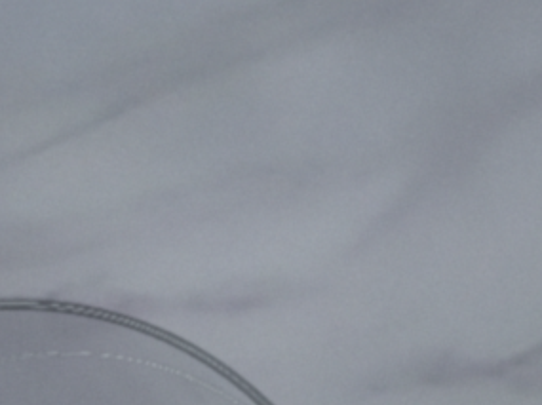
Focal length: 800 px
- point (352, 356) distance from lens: 243 mm
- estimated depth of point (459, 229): 259 mm
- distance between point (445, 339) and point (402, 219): 43 mm
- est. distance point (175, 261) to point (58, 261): 38 mm
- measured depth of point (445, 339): 243 mm
